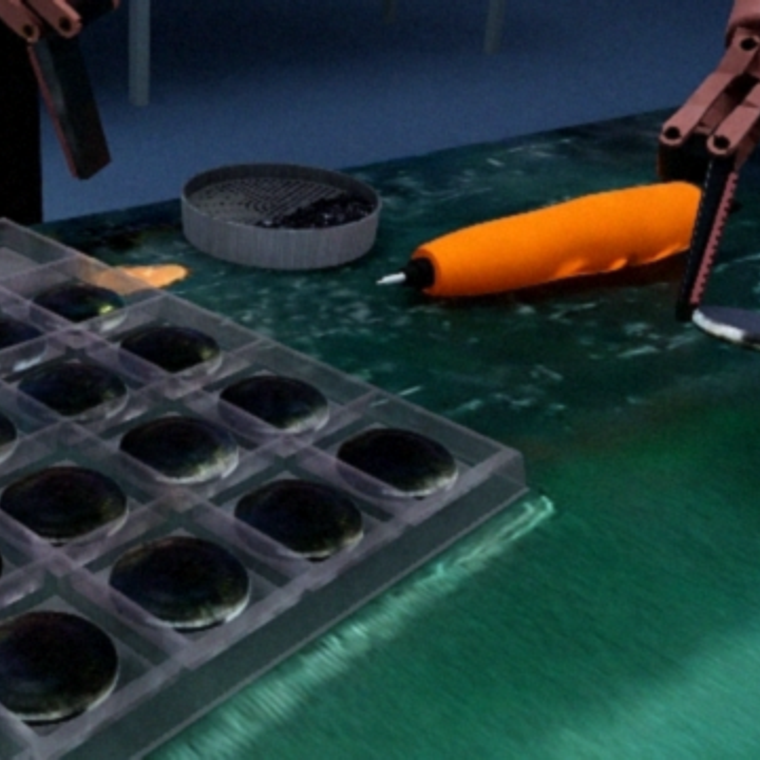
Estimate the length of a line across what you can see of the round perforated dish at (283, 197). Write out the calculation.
Actual size ~ 10.6 cm
Opposite edges: (181, 216), (379, 216)
Size in the image = 379 - 181 = 198 px
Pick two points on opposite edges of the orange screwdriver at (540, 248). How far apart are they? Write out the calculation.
Actual size ~ 3.6 cm
Opposite edges: (534, 211), (547, 280)
Size in the image = sqrt((547 - 534)**2 + (280 - 211)**2) = 70 px
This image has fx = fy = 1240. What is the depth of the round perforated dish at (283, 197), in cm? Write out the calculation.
Distance from the camera = focal length * actual size / size in the image = 1240 * 10.6 / 198 = 66.4 cm
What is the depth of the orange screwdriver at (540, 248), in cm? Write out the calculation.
Distance from the camera = focal length * actual size / size in the image = 1240 * 3.6 / 70 = 63.8 cm
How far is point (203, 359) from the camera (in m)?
0.530
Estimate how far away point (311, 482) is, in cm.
44.8
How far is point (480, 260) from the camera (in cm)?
61.0
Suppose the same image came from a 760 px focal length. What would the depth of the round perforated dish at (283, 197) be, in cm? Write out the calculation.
Distance from the camera = focal length * actual size / size in the image = 760 * 10.6 / 198 = 40.7 cm
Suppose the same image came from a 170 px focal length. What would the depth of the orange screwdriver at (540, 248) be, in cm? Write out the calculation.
Distance from the camera = focal length * actual size / size in the image = 170 * 3.6 / 70 = 8.7 cm
